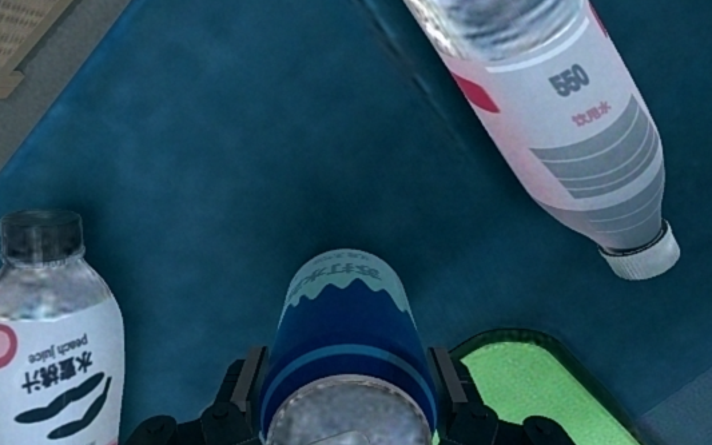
- Would you say the spot at pixel (549,177) is behind the spot at pixel (436,155), depth-wise, from the camera's view?
a: Yes b: No
- b
- Would you say the spot at pixel (448,43) is behind the spot at pixel (170,436), depth-wise, from the camera's view?
a: No b: Yes
- b
- Would you say the spot at pixel (152,187) is behind the spot at pixel (552,111), depth-wise, from the camera's view?
a: No b: Yes
- b
- What's the camera's distance to the spot at pixel (221,135)?
a: 549 millimeters b: 232 millimeters c: 845 millimeters d: 357 millimeters
- b
